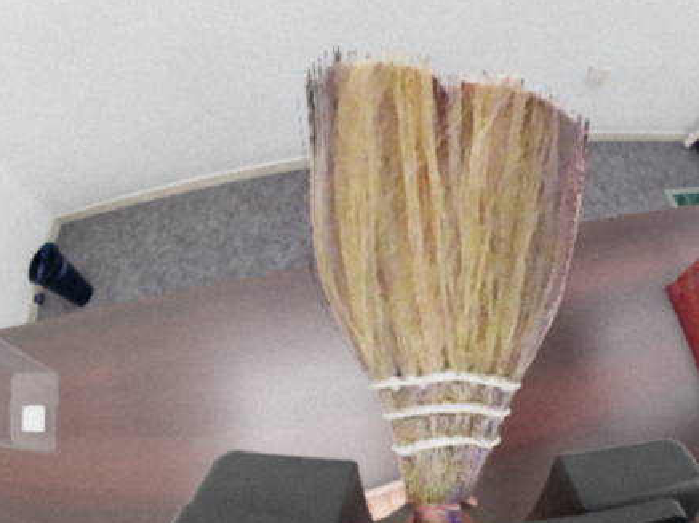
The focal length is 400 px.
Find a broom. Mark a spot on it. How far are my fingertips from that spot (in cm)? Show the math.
Where the fingertips would meet: pixel (433, 510), depth ≈ 13.9 cm
Broom: pixel (455, 239), depth ≈ 16.4 cm
Forward = object depth − fingertip depth = 16.4 − 13.9 = 2.5 cm
Right of the fingertips ≈ 1.0 cm
Down from the fingertips ≈ -10.6 cm
Distance = √(forward² + right² + down²) = √(2.5² + 1.0² + (-10.6)²) = 10.9 cm
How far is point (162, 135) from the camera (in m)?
1.191
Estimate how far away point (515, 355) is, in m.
0.154
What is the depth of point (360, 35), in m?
1.039
